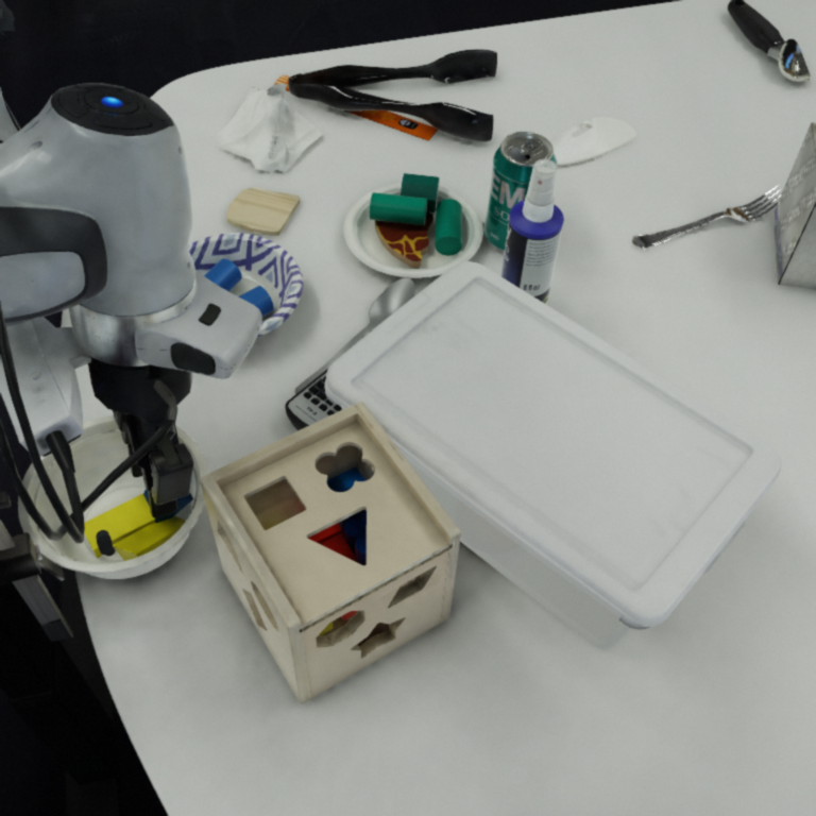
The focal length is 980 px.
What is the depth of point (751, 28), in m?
1.321
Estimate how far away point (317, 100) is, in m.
1.217
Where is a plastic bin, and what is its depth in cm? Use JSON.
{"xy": [534, 570], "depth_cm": 76.8}
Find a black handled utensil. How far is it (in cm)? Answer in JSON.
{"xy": [792, 63], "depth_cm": 129.0}
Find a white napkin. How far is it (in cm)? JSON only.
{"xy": [271, 130], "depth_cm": 115.5}
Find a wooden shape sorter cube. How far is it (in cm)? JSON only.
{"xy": [265, 538], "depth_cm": 70.1}
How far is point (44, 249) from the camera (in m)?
0.567
